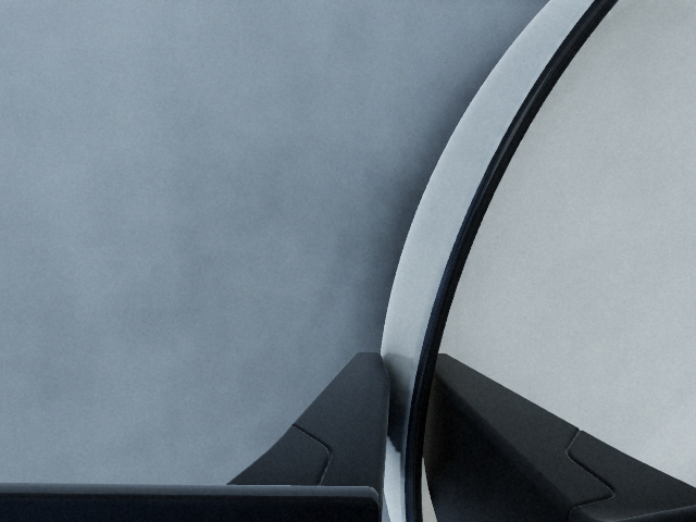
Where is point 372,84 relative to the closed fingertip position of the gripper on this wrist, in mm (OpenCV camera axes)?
(-3, -52, 7)

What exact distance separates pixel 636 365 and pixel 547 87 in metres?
0.101

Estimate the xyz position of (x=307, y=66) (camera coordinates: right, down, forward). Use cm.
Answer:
(-0.7, -3.2, 10.8)

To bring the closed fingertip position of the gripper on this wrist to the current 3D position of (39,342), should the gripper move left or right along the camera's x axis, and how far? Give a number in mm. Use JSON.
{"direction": "left", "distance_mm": 55}

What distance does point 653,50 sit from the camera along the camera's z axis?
13.2 cm

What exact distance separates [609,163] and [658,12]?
1.19 inches

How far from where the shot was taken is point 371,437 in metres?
0.070

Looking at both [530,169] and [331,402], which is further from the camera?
[530,169]

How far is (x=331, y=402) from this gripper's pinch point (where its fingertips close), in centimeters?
3.0

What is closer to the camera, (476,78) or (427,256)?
(427,256)

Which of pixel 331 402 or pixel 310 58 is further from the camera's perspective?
pixel 310 58

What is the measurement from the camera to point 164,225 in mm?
104

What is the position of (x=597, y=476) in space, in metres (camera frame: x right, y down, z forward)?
(0.024, 0.020, 0.062)

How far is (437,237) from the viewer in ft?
0.300

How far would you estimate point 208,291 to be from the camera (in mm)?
111

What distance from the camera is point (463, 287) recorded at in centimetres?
12.8

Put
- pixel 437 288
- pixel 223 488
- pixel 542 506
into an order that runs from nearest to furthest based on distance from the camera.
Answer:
pixel 223 488
pixel 542 506
pixel 437 288

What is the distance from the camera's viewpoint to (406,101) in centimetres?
12.0

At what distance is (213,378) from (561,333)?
3.03 inches

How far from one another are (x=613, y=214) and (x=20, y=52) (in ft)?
0.382

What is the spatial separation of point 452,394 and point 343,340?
4.5cm

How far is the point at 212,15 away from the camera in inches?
3.88

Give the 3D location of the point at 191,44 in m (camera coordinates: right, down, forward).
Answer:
(-0.024, -0.033, 0.098)

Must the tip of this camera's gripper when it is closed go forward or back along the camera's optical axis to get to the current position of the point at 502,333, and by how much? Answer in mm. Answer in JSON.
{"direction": "forward", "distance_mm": 28}

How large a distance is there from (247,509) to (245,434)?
0.310 feet

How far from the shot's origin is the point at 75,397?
0.105 m

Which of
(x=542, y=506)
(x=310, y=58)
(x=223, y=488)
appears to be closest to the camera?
(x=223, y=488)
